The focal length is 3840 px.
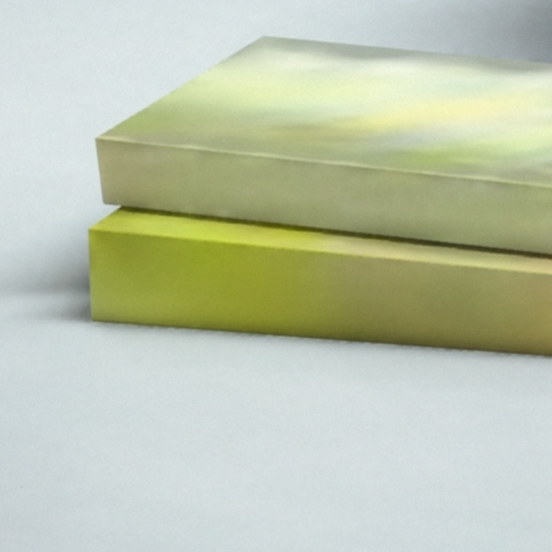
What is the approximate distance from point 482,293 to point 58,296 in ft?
0.234

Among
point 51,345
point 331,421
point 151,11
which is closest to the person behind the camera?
point 331,421

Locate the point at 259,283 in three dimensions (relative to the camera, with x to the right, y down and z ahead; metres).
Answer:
(-0.002, 0.001, 0.577)

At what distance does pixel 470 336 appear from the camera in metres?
0.571

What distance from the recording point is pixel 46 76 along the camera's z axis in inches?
29.36

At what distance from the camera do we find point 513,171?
0.579 m

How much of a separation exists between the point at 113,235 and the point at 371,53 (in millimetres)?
89

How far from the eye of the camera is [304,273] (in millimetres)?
575

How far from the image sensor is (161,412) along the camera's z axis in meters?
0.543

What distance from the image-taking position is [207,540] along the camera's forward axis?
1.616 ft

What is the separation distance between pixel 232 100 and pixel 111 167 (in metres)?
0.034

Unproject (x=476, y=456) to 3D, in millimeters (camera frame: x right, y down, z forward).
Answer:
(27, 25, 525)

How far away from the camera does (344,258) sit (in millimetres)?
572

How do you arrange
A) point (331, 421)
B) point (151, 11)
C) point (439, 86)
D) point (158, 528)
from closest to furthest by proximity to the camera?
point (158, 528), point (331, 421), point (439, 86), point (151, 11)

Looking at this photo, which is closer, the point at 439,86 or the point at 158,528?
the point at 158,528

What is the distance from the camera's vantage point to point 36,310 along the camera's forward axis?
1.942 feet

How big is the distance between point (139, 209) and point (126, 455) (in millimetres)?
76

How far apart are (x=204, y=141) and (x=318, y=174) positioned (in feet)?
0.069

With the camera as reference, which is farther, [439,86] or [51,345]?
[439,86]

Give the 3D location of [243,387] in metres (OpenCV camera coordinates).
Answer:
(-0.005, 0.016, 0.554)

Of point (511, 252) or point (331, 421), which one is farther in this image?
point (511, 252)

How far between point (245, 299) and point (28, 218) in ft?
0.252

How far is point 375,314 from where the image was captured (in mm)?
573
